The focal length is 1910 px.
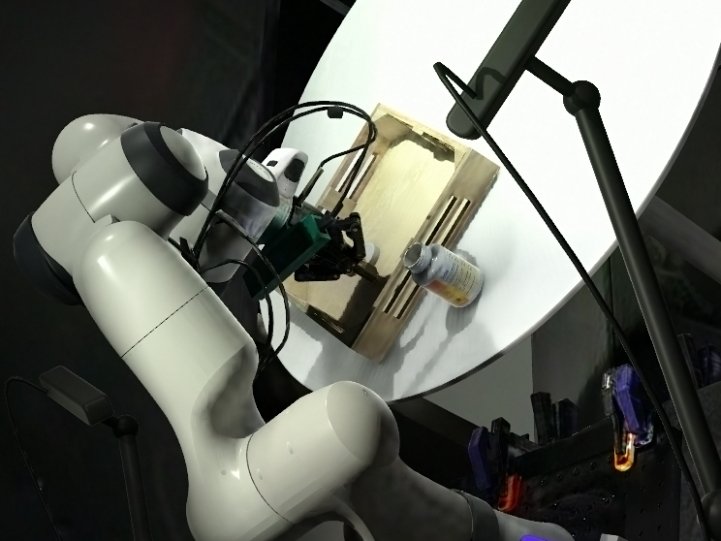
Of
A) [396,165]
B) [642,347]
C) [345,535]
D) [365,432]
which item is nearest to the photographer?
[365,432]

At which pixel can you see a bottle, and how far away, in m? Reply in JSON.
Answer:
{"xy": [450, 273], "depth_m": 2.329}

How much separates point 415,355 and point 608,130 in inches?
14.68

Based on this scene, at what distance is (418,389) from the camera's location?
236.6cm

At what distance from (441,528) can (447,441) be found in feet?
4.890

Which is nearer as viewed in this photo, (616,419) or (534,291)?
(616,419)

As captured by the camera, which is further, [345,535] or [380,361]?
[380,361]

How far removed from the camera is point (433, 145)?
8.502 feet

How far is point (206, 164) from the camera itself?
230.4 cm

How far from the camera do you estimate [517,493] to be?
2166mm

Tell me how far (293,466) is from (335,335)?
2.249 feet

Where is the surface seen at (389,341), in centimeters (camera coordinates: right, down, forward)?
(3.7, 9.1, 244.9)

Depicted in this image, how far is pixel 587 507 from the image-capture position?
2067 millimetres

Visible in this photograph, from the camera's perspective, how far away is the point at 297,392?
10.737ft

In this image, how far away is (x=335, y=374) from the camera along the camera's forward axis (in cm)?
252.6

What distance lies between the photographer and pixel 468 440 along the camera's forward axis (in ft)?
11.190

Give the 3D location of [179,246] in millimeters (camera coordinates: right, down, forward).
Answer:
(-214, -28, 2254)

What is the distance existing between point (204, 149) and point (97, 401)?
33.5 cm
